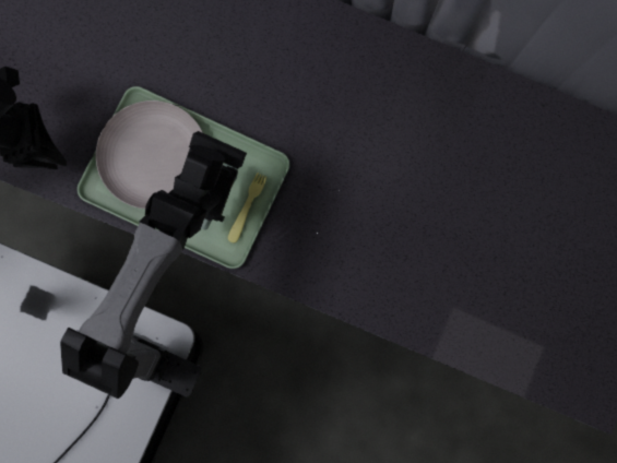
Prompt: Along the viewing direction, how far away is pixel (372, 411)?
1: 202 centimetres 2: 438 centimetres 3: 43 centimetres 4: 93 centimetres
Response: 1

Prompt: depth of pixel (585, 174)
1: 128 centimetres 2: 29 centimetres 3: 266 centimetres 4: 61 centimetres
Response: 1

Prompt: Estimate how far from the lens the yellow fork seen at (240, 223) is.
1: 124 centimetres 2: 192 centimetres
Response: 1

